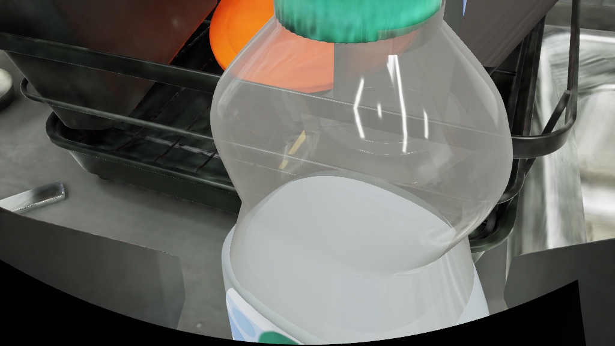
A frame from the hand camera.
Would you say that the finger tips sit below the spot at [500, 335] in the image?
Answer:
No.
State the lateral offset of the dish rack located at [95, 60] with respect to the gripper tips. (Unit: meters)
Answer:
0.107 to the left
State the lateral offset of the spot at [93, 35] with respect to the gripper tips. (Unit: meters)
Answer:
0.123 to the left
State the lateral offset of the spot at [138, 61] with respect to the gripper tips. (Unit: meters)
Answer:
0.084 to the left
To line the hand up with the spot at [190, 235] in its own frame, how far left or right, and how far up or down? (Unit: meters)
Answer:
0.081 to the left; 0.118 down
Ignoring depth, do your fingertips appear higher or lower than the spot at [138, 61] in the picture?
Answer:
Lower.
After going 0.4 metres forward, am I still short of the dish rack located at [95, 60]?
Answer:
No.
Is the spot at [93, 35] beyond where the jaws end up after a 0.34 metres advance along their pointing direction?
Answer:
No.
